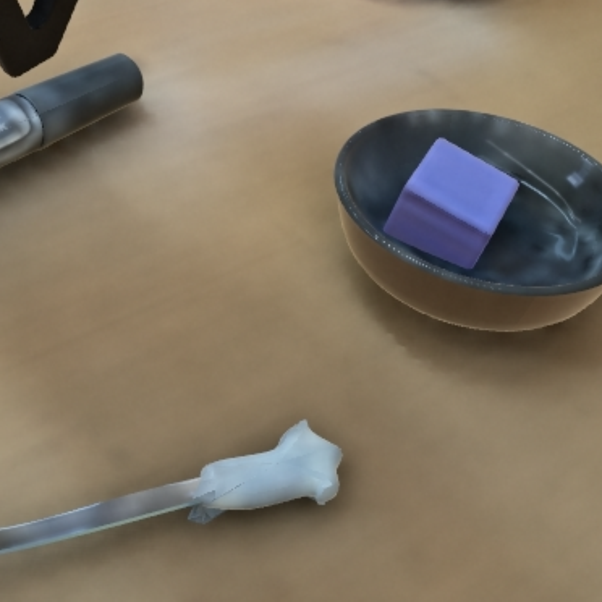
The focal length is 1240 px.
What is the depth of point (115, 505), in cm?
28.4
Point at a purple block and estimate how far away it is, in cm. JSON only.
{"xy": [447, 219], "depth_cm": 35.6}
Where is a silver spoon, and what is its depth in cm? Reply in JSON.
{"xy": [267, 483], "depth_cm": 29.6}
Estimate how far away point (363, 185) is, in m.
0.377
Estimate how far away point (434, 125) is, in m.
0.398
